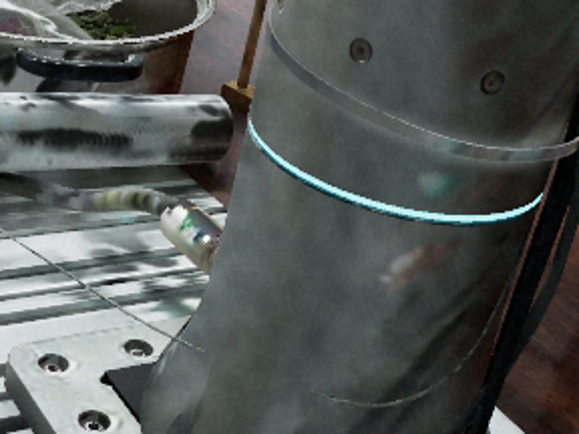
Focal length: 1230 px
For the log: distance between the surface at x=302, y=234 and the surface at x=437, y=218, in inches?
2.0 inches.
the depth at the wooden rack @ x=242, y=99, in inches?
36.7 inches.
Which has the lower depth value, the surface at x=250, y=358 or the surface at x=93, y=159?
The surface at x=250, y=358.
